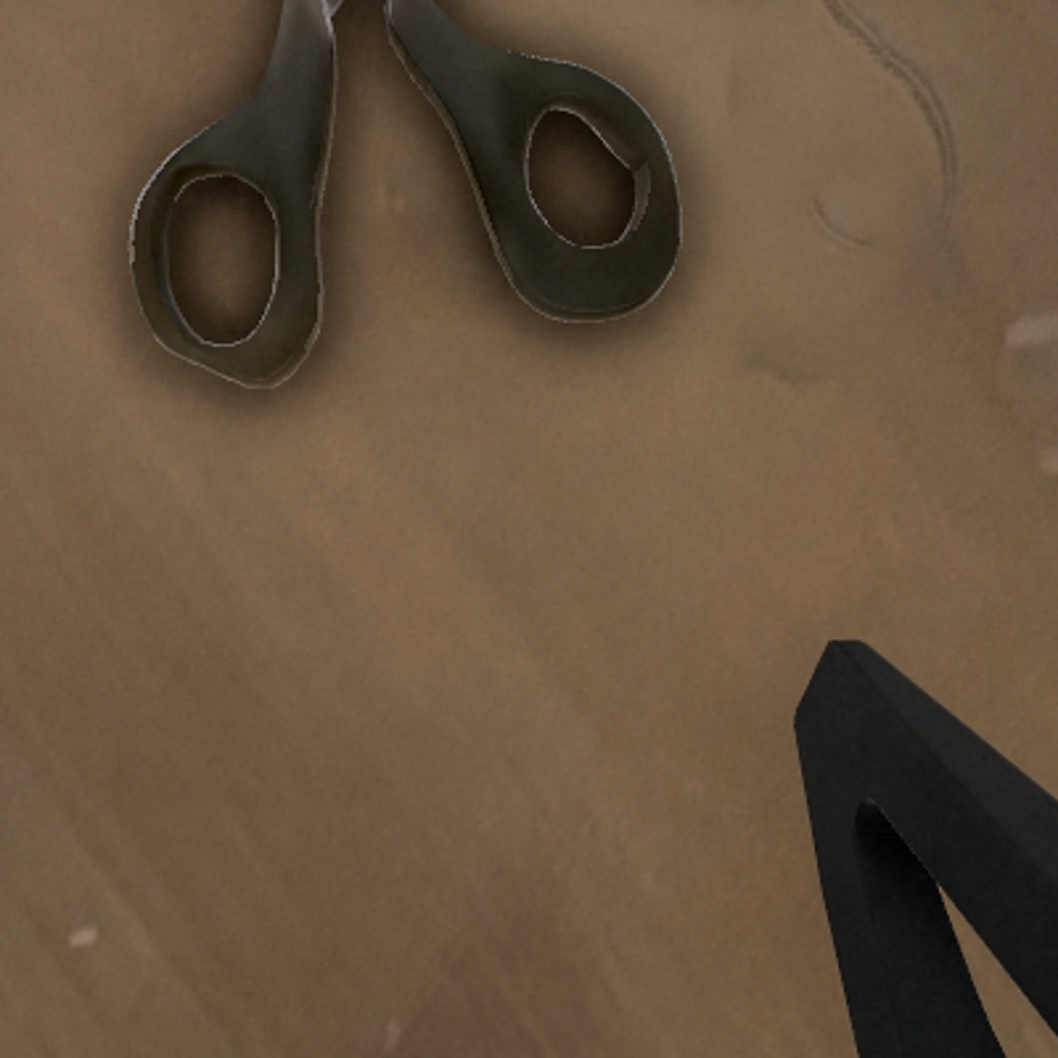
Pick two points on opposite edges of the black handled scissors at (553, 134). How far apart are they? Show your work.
Actual size ≈ 2.9 cm
Endpoints: (468, 176), (631, 96)
Size in pixels = √((631 - 468)² + (176 - 96)²) = 182 px
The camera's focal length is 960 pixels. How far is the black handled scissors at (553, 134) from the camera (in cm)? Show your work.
Distance = focal length · actual size / size in pixels = 960 · 2.9 / 182 = 15.3 cm
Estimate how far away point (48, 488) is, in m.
0.17
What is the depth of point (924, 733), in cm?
7.9
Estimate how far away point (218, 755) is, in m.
0.16
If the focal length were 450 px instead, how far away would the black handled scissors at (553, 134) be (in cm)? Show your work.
Distance = focal length · actual size / size in pixels = 450 · 2.9 / 182 = 7.2 cm
